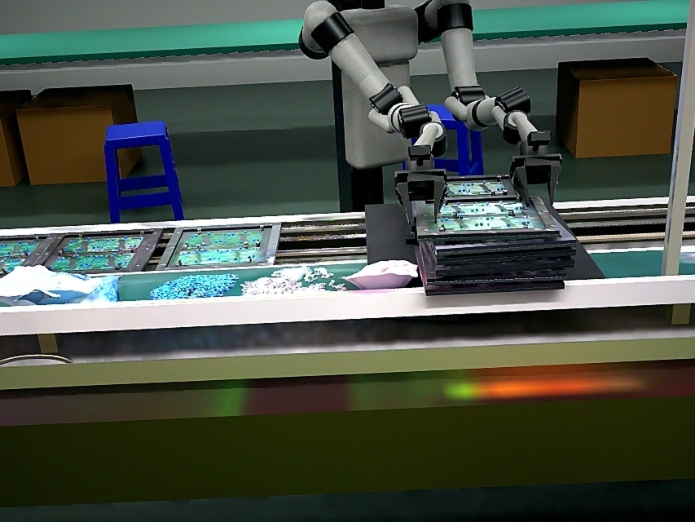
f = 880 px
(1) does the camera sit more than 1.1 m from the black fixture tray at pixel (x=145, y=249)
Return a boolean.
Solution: true
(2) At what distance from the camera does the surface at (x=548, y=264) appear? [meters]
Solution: 1.63 m
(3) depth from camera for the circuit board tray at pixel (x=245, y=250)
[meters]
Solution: 2.01 m
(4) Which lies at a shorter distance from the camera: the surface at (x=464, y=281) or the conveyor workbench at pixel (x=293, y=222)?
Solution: the surface at (x=464, y=281)
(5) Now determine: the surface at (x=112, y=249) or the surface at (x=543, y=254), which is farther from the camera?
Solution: the surface at (x=112, y=249)
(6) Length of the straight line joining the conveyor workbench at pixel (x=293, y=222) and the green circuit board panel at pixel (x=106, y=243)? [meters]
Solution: 0.45 m
